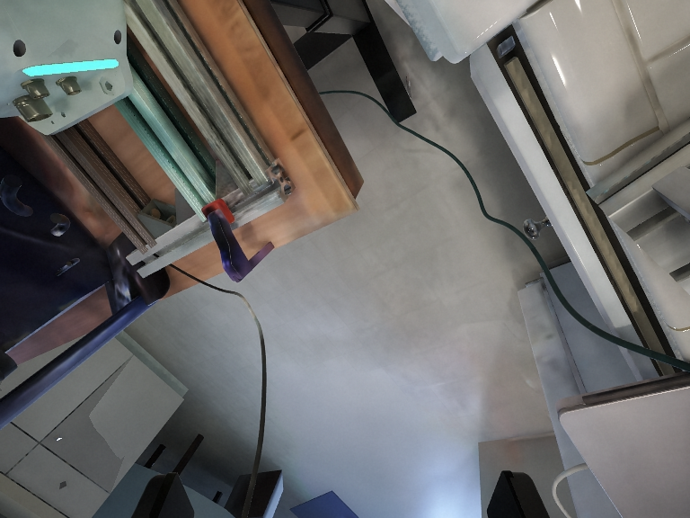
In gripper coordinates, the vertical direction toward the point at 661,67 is up.
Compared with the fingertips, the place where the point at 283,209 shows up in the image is higher.
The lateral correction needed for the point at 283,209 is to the left.
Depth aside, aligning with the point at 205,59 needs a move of 13.2 cm left and 11.3 cm up.
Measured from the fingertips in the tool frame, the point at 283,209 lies 7.2 cm left, 4.0 cm down and 31.4 cm forward.
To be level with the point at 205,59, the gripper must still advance 30.7 cm.
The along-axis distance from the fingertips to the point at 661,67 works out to 15.2 cm.
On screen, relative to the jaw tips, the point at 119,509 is lower.
